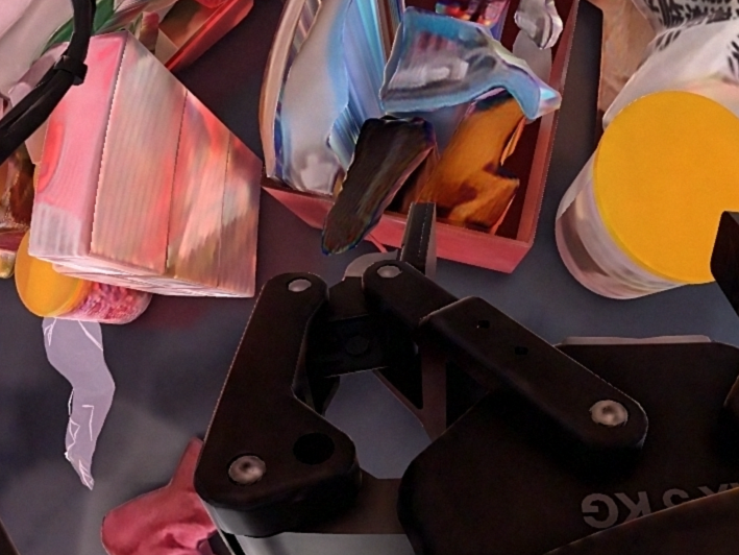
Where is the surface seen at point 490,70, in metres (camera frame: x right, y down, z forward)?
(0.058, -0.102, 0.248)

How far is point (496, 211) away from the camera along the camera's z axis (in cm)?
28.0

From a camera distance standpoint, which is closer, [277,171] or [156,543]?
[277,171]

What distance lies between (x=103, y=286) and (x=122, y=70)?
173 millimetres

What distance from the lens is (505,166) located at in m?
0.372

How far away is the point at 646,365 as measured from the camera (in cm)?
8.5

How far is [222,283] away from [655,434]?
0.302 meters

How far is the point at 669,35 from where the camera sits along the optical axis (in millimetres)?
260

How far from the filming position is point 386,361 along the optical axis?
0.118 m

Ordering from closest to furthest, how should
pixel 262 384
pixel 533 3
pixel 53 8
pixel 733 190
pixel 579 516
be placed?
pixel 579 516
pixel 262 384
pixel 733 190
pixel 533 3
pixel 53 8

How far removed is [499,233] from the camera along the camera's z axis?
1.206 feet

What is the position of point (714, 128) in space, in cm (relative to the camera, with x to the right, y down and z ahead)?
(17.5, -7.5, 22.9)

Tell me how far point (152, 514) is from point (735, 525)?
16.35 inches

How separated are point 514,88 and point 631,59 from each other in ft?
0.557

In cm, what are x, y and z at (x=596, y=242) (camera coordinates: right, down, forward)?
(12.1, -1.8, 27.1)

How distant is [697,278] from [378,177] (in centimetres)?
16.6

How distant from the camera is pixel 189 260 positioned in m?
0.295

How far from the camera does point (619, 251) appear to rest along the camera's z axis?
248mm

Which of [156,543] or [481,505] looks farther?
[156,543]

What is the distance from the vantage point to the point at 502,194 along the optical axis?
0.284 metres

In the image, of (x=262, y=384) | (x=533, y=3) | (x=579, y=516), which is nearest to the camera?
(x=579, y=516)

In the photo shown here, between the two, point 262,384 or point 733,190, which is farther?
point 733,190

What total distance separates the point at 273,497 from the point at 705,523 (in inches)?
2.07
